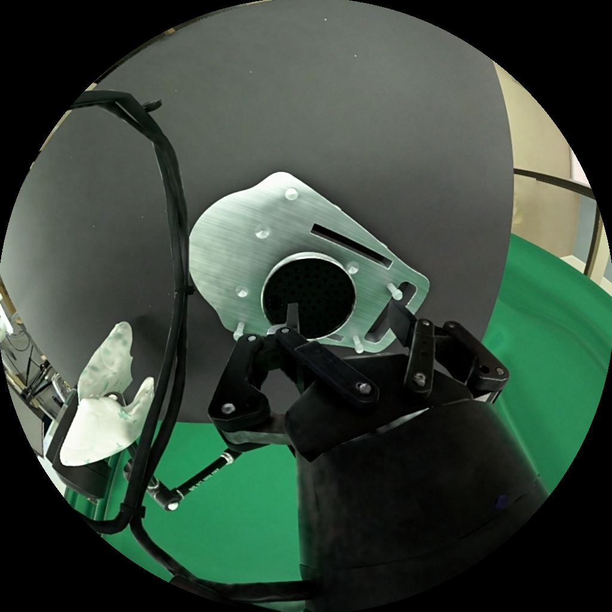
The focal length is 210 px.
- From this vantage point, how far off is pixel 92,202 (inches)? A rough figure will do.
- roughly 6 inches
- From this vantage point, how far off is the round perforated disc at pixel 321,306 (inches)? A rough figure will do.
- roughly 8 inches
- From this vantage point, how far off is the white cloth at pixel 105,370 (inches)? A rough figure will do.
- roughly 6 inches
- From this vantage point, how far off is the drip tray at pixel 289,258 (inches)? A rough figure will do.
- roughly 7 inches
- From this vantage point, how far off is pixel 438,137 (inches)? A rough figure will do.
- roughly 6 inches
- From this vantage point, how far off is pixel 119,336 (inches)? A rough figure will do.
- roughly 7 inches
